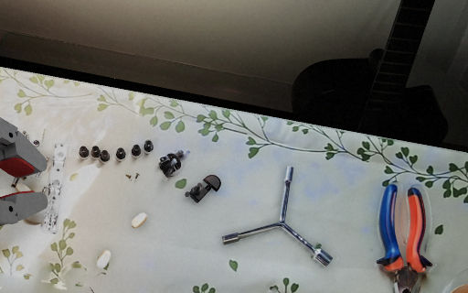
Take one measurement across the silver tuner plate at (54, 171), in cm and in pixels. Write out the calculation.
Actual span ≈ 10.1 cm
Opposite edges: (49, 230), (61, 143)
Apparent span = √((61 − 49)² + (230 − 143)²) = 88 px
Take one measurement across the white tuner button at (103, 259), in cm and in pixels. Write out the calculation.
Actual span ≈ 2.1 cm
Opposite edges: (99, 268), (108, 251)
Apparent span = √((108 − 99)² + (268 − 251)²) = 19 px
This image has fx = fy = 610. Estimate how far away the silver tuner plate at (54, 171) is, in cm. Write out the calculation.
Distance from the camera = focal length × actual span ÷ apparent span = 610 × 10.1 ÷ 88 = 70.0 cm
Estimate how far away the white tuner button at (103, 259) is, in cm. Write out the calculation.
Distance from the camera = focal length × actual span ÷ apparent span = 610 × 2.1 ÷ 19 = 67.4 cm
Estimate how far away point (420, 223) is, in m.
0.729
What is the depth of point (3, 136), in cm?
61.9
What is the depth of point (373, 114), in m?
1.047
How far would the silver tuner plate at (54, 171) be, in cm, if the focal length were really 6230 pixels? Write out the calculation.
Distance from the camera = focal length × actual span ÷ apparent span = 6230 × 10.1 ÷ 88 = 715.0 cm
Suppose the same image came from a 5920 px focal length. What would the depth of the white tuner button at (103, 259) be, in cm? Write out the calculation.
Distance from the camera = focal length × actual span ÷ apparent span = 5920 × 2.1 ÷ 19 = 654.3 cm
